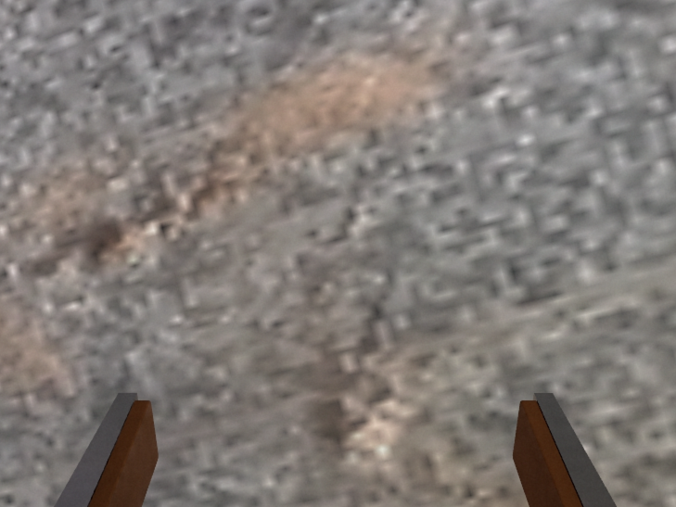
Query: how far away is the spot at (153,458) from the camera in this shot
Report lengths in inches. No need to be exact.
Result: ~5 in.
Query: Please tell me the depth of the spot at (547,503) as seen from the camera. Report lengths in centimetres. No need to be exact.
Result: ~12 cm.
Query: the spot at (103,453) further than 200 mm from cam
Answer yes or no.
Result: No.
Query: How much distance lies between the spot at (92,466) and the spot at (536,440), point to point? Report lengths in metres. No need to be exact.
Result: ~0.08 m.
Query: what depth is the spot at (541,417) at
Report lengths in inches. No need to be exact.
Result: ~5 in.
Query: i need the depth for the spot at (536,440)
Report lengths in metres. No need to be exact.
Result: ~0.12 m.
